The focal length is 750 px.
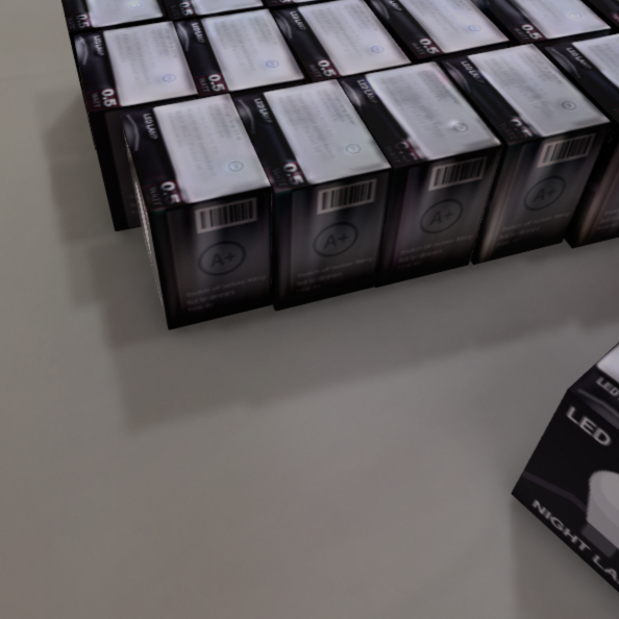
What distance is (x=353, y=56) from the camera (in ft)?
0.878

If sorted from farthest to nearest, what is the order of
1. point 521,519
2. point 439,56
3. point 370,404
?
point 439,56
point 370,404
point 521,519

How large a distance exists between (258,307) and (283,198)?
0.055m

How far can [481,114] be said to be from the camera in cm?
24.9

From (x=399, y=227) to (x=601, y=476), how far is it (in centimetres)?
10.1

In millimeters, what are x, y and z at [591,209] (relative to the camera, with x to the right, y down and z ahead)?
(102, -36, 275)

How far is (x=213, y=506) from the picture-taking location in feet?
0.737

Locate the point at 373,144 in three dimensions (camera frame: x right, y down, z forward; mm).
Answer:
(20, -53, 237)

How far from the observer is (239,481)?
0.753ft

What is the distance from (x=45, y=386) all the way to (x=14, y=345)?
22 millimetres

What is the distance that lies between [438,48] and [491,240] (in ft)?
0.239

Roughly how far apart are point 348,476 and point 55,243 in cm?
14.4

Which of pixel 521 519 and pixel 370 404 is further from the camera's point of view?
pixel 370 404

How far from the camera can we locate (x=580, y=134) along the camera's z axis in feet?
0.811

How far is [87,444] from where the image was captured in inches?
9.24

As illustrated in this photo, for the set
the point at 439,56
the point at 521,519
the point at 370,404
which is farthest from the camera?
the point at 439,56

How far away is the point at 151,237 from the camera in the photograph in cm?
22.4

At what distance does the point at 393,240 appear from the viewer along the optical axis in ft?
0.845

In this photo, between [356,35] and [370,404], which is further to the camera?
[356,35]

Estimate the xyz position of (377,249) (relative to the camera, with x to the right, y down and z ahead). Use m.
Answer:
(0.023, -0.021, 0.260)

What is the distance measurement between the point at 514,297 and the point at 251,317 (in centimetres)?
9.6

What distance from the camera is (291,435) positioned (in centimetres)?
24.0
